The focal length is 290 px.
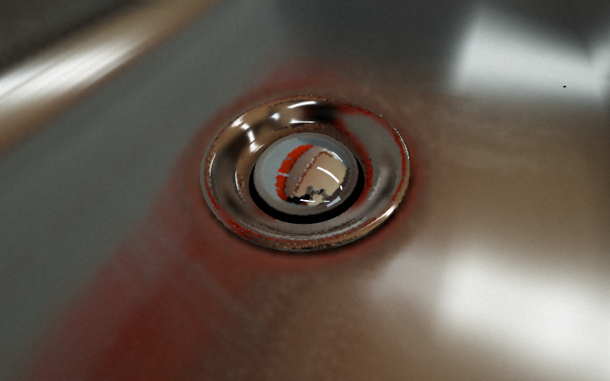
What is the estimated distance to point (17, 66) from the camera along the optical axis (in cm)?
11.4

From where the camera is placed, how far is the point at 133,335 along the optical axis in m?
0.070

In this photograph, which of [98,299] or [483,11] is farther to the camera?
[483,11]

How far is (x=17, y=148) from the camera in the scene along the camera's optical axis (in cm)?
11.0

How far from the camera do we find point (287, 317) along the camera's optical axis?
71 mm

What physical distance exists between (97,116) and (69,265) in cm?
7.0

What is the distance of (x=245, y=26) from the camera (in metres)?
0.167

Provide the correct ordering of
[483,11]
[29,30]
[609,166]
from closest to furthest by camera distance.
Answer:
[609,166] < [29,30] < [483,11]

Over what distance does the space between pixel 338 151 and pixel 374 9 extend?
0.374 feet

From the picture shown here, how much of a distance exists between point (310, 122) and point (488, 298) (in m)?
0.090

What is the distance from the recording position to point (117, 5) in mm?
142

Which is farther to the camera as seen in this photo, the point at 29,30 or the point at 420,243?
the point at 29,30

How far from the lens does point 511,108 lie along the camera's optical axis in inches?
4.38

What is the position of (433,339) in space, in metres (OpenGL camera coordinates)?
(0.029, -0.033, -0.066)

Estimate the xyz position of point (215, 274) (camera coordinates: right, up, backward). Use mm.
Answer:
(-24, -22, -79)

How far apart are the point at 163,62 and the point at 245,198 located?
0.303 ft

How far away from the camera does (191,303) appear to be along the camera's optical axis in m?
0.074

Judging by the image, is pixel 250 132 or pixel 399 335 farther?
pixel 250 132

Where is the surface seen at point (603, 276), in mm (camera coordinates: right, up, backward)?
(72, -21, -71)

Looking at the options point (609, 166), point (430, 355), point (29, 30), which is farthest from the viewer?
point (29, 30)

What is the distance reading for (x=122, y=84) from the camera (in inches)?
5.32

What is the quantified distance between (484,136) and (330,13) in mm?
118

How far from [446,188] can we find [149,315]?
0.296ft
